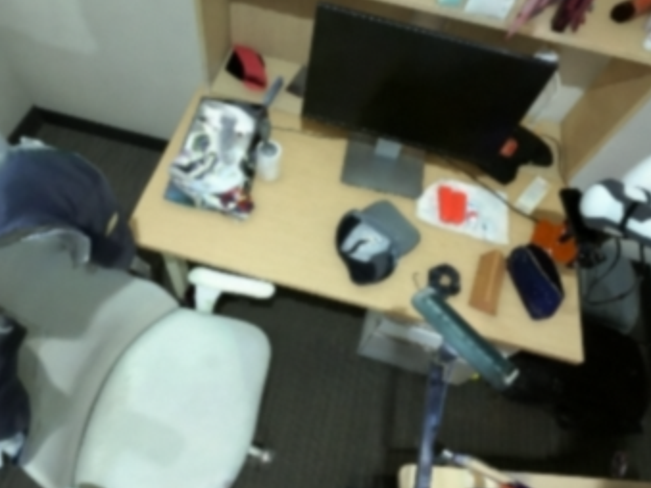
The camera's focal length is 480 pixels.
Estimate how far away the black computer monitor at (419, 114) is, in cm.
120.7
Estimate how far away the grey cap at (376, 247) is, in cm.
125.4
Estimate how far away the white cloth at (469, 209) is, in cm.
139.1
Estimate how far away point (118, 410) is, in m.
1.30
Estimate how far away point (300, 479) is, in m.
1.67
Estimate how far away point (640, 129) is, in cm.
157.8
